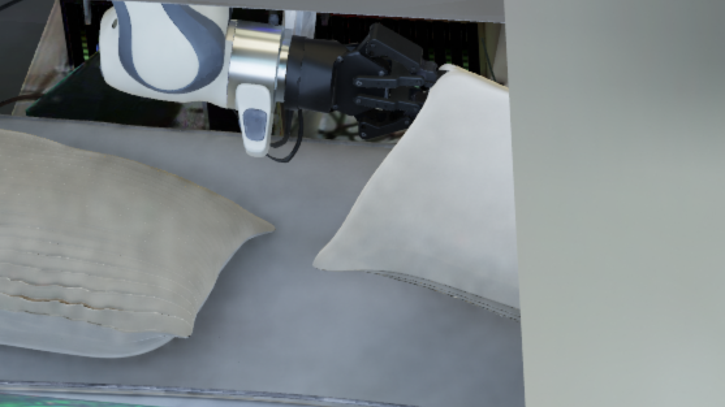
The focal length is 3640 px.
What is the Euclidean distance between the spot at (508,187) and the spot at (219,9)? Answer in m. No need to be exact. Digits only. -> 0.3
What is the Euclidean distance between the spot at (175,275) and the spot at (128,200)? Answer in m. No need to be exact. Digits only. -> 0.1
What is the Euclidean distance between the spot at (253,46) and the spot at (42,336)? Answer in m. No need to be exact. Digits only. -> 0.3
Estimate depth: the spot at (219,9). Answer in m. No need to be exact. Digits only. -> 3.5
